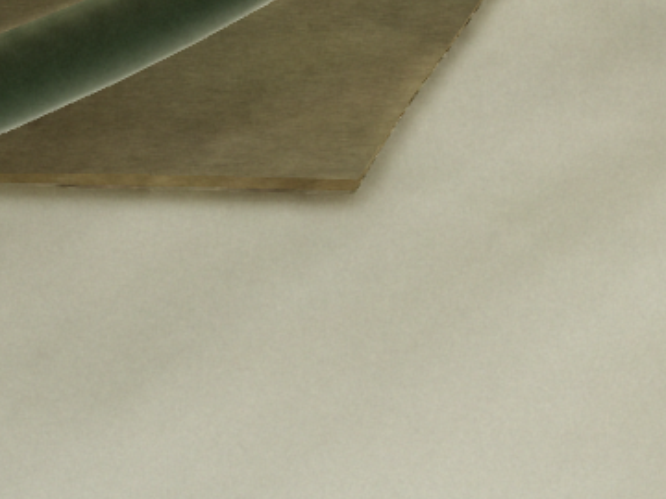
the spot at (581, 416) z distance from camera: 271 mm
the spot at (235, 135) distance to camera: 352 mm
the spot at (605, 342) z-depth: 289 mm
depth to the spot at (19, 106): 263 mm
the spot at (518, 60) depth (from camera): 387 mm
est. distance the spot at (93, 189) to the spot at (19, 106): 78 mm
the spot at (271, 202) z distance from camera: 334 mm
